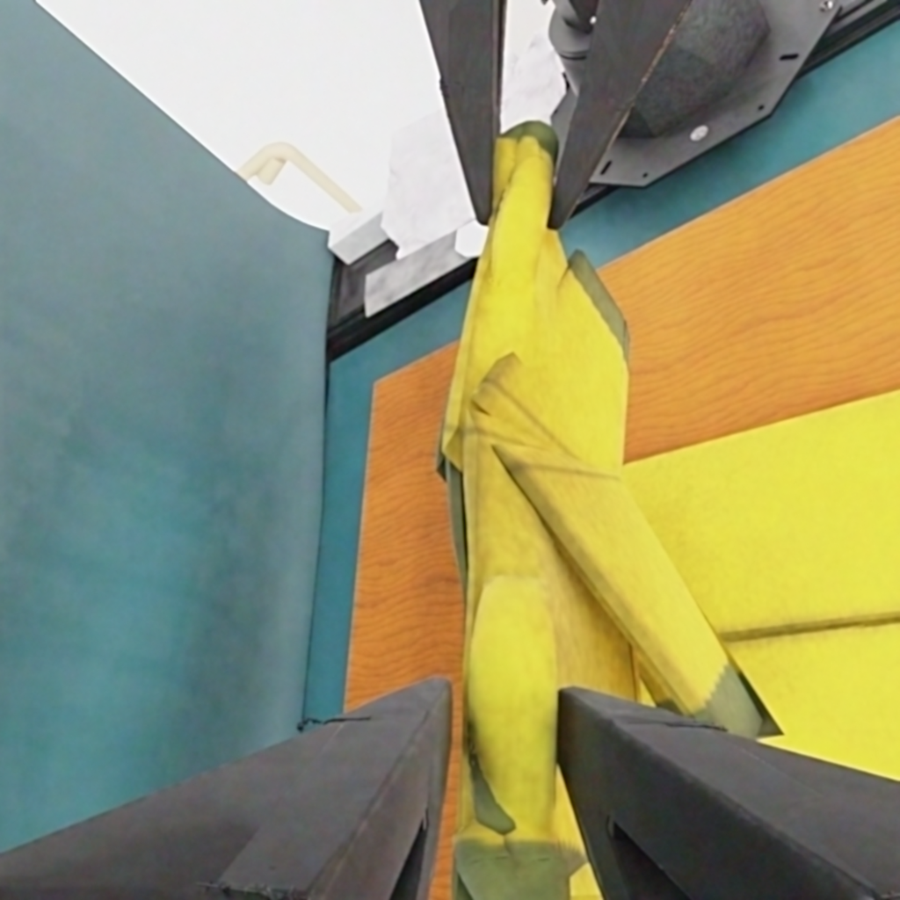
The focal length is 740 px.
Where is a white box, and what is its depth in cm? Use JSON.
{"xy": [348, 238], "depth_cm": 78.0}
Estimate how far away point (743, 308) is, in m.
0.328
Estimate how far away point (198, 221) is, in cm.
68.6
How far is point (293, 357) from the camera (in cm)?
70.1
